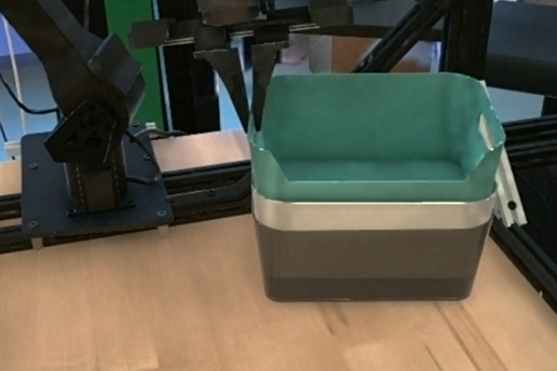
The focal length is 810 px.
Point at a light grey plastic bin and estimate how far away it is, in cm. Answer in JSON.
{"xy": [383, 218], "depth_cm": 62.9}
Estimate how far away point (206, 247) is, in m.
0.761
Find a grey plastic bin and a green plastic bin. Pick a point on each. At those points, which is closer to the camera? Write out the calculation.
Grey plastic bin: at (417, 277), depth: about 66.7 cm
Green plastic bin: at (300, 154), depth: about 74.6 cm
Compare the depths: 66.7 < 74.6
Closer to the camera: grey plastic bin
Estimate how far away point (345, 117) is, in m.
0.730
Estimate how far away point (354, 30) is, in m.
1.074
